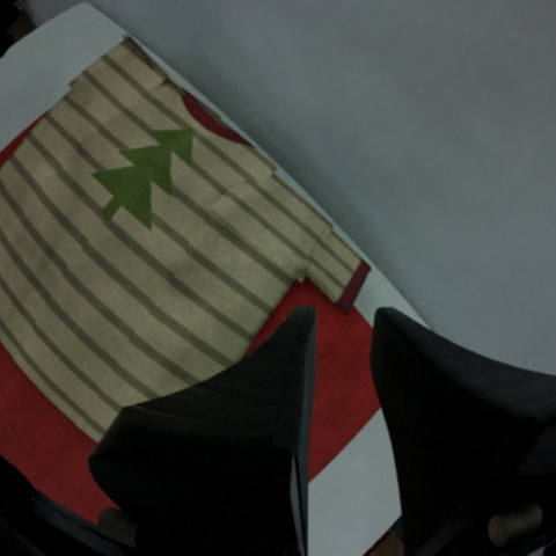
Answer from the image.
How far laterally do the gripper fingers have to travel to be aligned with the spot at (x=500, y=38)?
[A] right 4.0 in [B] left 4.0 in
[A] right 4.0 in
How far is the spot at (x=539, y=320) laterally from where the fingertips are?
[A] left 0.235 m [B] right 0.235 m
[B] right 0.235 m
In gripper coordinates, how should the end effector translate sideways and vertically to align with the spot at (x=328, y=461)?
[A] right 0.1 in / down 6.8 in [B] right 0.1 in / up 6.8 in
[A] right 0.1 in / down 6.8 in
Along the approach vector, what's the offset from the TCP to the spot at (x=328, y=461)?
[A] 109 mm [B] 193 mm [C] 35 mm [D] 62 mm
[D] 62 mm
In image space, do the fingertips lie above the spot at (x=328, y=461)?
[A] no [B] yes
[B] yes
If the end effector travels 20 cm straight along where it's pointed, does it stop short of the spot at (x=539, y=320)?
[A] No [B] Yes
[A] No
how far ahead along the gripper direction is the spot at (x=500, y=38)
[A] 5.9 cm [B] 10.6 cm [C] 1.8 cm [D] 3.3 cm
[A] 5.9 cm
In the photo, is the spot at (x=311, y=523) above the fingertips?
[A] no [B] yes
[A] no
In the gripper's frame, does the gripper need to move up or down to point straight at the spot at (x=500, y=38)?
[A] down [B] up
[B] up
